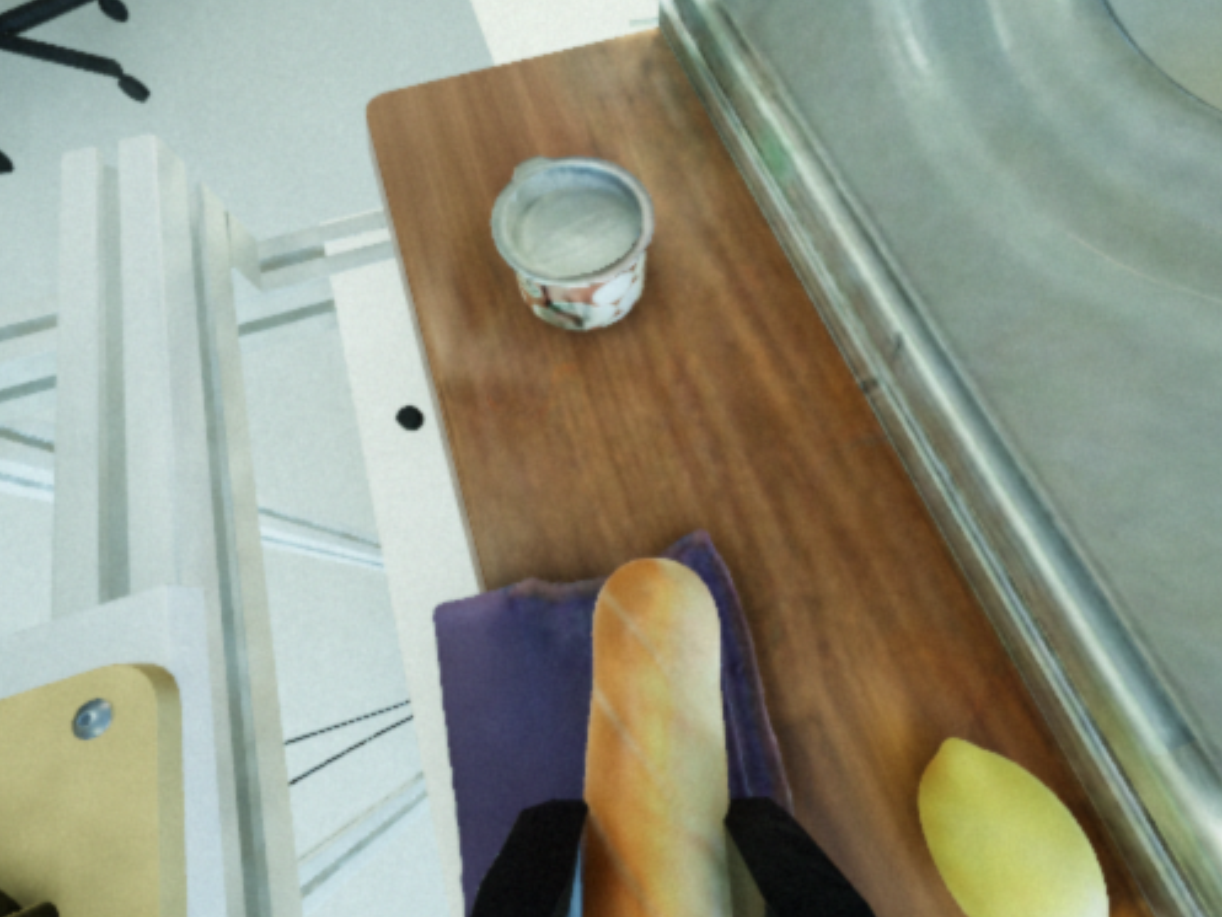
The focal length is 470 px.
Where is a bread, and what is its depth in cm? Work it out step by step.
Pixel: (670, 856)
Edges: (585, 759), (725, 759)
Apparent size = 725 - 585 = 140 px
Real size ≈ 3.0 cm
Distance = focal length × real size / apparent size = 470 × 3.0 / 140 = 10.1 cm
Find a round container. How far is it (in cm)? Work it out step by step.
Pixel: (579, 200)
Edges: (572, 157), (572, 329)
Apparent size = 329 - 157 = 172 px
Real size ≈ 7.1 cm
Distance = focal length × real size / apparent size = 470 × 7.1 / 172 = 19.4 cm
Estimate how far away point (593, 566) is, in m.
0.183
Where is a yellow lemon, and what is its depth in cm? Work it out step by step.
Pixel: (994, 876)
Edges: (952, 894), (1071, 815)
Apparent size = √((1071 - 952)² + (894 - 815)²) = 143 px
Real size ≈ 3.9 cm
Distance = focal length × real size / apparent size = 470 × 3.9 / 143 = 12.8 cm
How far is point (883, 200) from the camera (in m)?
0.171
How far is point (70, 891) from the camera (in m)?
0.104
